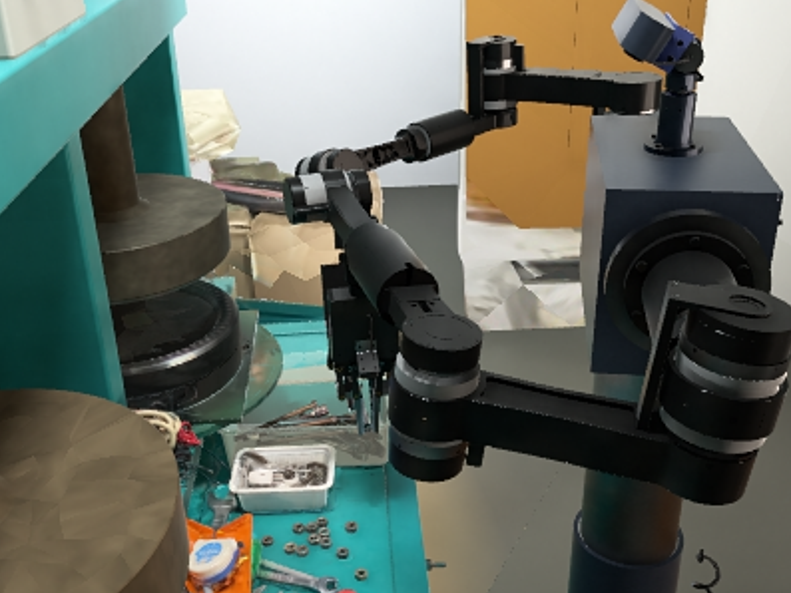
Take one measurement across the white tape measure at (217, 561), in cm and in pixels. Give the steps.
Real span ~ 5.8 cm
Edge pixels: (217, 539), (217, 583)
Apparent span = 583 - 539 = 44 px
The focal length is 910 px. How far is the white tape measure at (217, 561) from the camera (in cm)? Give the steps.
Distance = focal length * real span / apparent span = 910 * 5.8 / 44 = 120.0 cm
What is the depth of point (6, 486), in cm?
81.3
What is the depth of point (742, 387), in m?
0.727
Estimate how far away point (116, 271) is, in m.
1.266
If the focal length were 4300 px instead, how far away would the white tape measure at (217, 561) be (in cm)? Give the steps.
Distance = focal length * real span / apparent span = 4300 * 5.8 / 44 = 566.8 cm
